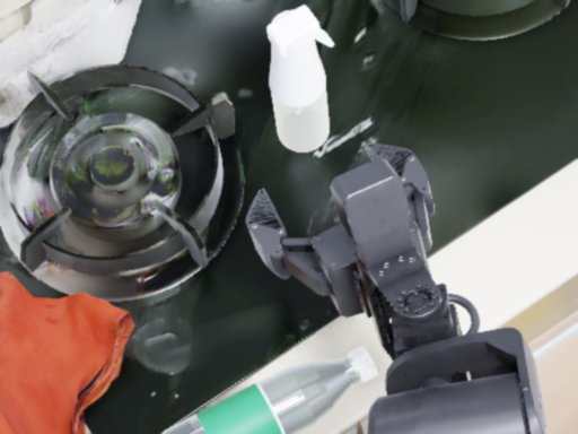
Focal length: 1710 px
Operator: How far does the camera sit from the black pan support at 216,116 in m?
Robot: 1.56 m.
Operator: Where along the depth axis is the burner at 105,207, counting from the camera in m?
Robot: 1.55 m.
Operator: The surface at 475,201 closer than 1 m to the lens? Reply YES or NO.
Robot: NO.
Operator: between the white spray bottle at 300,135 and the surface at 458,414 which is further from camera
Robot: The white spray bottle at 300,135.
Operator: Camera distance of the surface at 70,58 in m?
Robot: 1.63 m.
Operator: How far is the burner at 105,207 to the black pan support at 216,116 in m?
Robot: 0.13 m.
